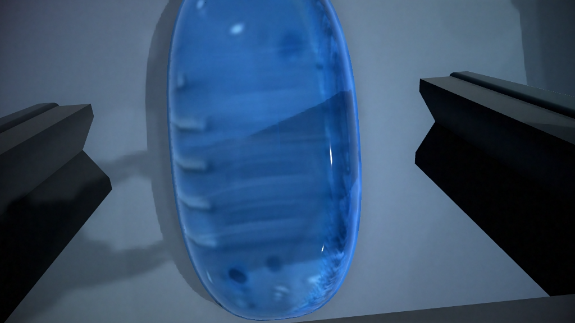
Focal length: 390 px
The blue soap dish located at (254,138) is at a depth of 4 inches.
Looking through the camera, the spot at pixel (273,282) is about 4 inches away.
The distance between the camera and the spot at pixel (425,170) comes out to 4 inches.
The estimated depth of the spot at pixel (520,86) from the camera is 3 inches.
